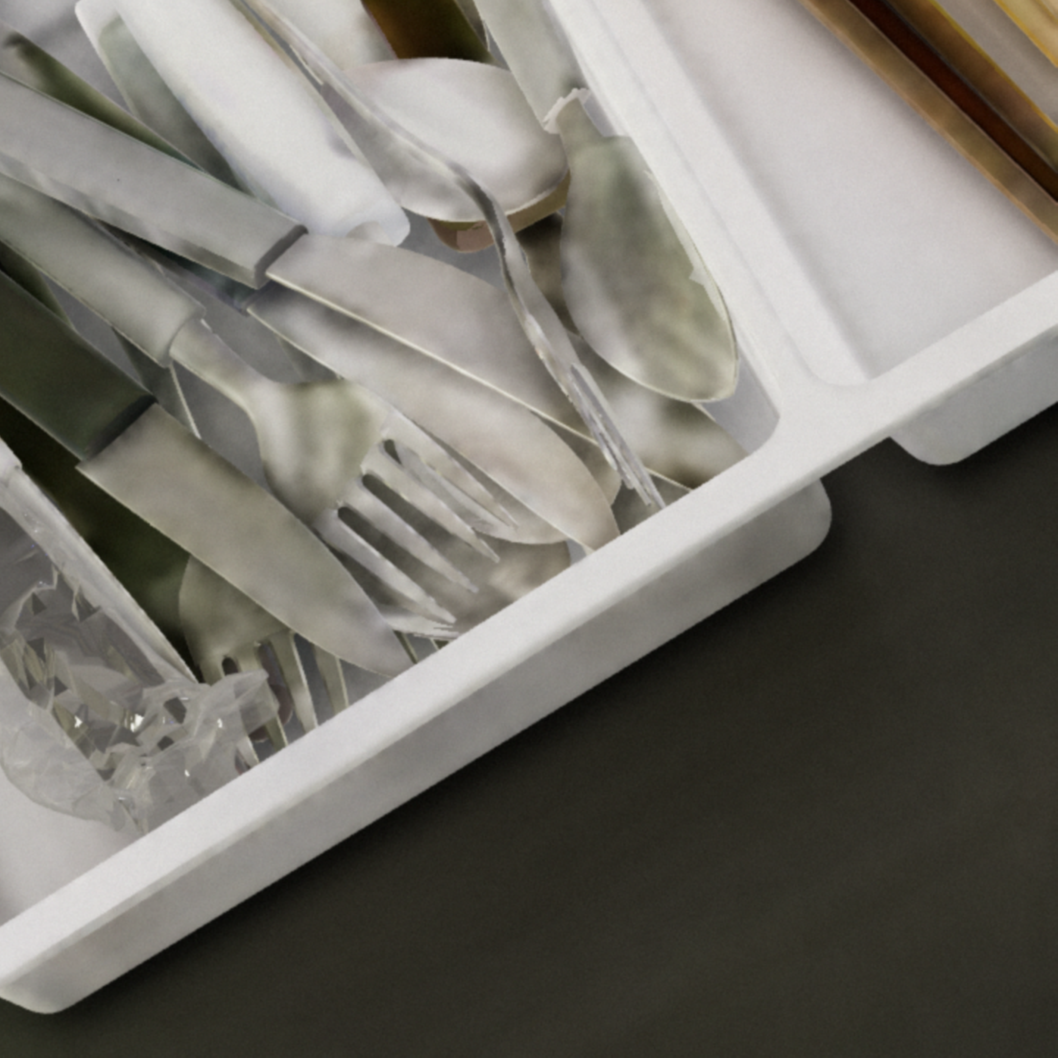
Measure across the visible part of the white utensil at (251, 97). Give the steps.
Actual span ≈ 2.2 cm
Edge pixels: (205, 135), (295, 63)
Span in the image = √((295 - 205)² + (135 - 63)²) = 115 px
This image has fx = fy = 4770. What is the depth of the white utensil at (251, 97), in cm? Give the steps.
Depth = focal length × actual span / span in the image = 4770 × 2.2 / 115 = 91.3 cm
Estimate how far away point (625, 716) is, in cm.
82.8
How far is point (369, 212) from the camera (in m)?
0.870
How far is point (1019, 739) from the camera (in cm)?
79.3
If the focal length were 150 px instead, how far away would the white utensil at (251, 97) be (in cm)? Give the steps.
Depth = focal length × actual span / span in the image = 150 × 2.2 / 115 = 2.9 cm
